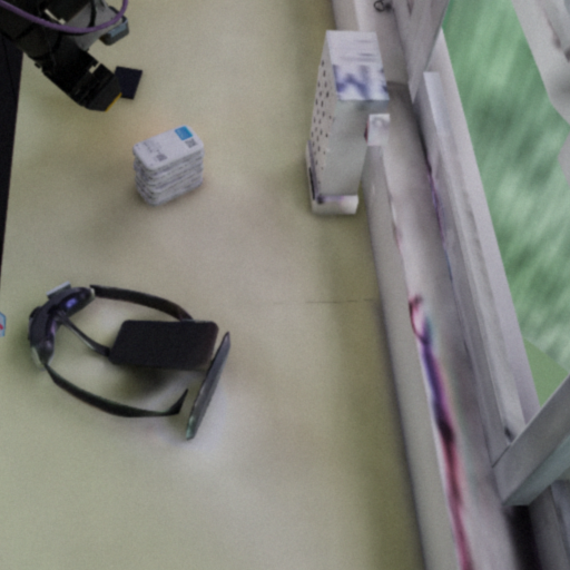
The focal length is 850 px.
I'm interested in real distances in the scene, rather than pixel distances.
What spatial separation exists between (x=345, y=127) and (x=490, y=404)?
1.546 feet

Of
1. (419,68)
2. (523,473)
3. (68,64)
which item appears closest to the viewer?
(523,473)

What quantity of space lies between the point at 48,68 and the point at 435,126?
0.549 meters

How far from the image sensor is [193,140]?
1350mm

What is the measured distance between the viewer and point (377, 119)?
1.223 meters

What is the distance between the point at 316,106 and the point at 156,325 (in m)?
0.448

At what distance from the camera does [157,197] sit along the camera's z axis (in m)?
1.368

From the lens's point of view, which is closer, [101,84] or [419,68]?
[101,84]

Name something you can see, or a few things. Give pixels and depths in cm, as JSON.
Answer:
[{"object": "white housing", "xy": [352, 202], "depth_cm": 139.2}, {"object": "black phone", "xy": [149, 347], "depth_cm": 120.5}, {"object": "black headband rig", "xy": [40, 322], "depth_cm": 119.4}, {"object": "white rounded slab", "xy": [149, 155], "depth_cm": 132.5}]

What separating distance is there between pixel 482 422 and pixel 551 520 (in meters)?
0.156

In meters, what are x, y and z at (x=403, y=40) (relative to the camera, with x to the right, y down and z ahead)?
(0.198, -0.408, 1.432)

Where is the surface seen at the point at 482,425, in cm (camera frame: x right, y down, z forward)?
(24.8, 17.7, 107.0)

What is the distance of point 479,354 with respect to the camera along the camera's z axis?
1.080 metres

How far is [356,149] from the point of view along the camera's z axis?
1.313 metres

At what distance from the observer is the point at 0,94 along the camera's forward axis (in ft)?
8.258

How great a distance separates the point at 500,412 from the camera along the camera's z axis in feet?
3.315

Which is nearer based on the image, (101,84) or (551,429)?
(551,429)

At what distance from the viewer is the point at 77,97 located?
1.159m
